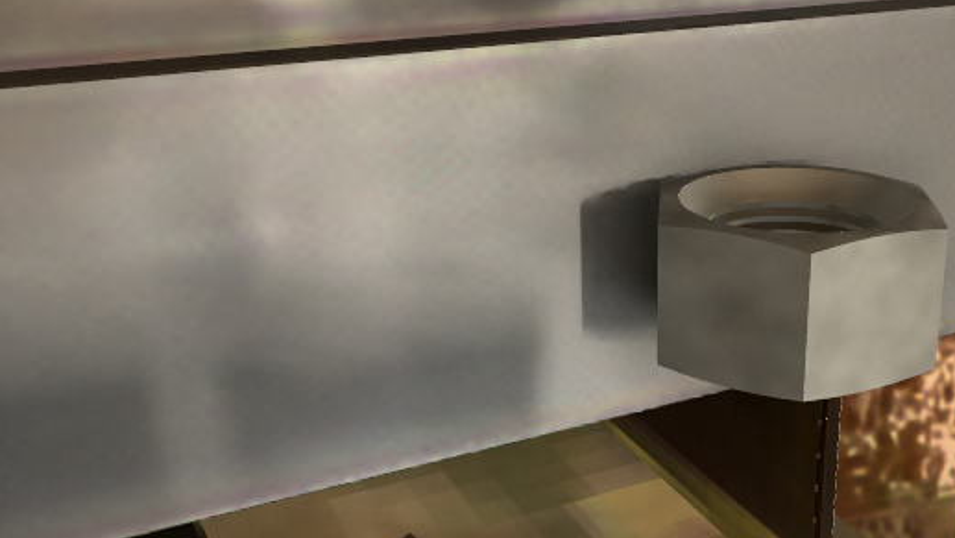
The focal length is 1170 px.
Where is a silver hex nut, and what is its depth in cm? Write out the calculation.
Position in the image: (808, 281)
Opposite edges: (658, 282), (943, 282)
Size in the image = 943 - 658 = 285 px
True size ≈ 3.3 cm
Depth = focal length · true size / size in the image = 1170 · 3.3 / 285 = 13.5 cm
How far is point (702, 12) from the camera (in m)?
0.16
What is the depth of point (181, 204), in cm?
12.4
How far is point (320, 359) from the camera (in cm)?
13.7
